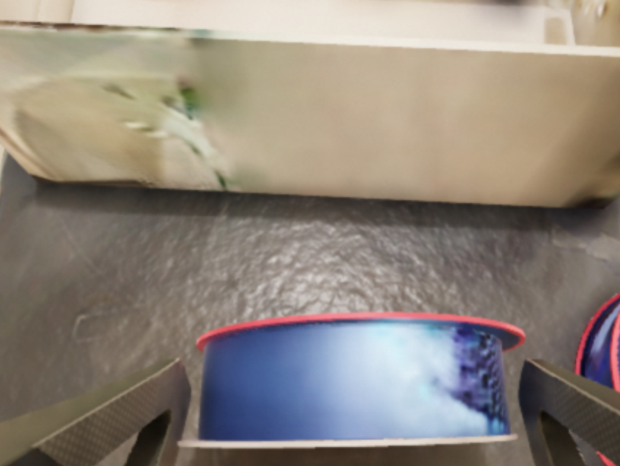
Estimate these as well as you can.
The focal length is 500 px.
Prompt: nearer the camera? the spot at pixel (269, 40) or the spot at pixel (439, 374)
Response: It's the spot at pixel (439, 374).

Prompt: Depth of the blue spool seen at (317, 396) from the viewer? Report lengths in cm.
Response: It's about 10.7 cm away.

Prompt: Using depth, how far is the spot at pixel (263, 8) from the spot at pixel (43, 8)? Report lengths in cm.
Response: Around 9.9 cm, point to point.

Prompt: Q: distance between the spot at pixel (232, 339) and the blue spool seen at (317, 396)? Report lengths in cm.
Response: 2.8 cm

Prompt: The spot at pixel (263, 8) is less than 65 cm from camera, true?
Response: Yep.

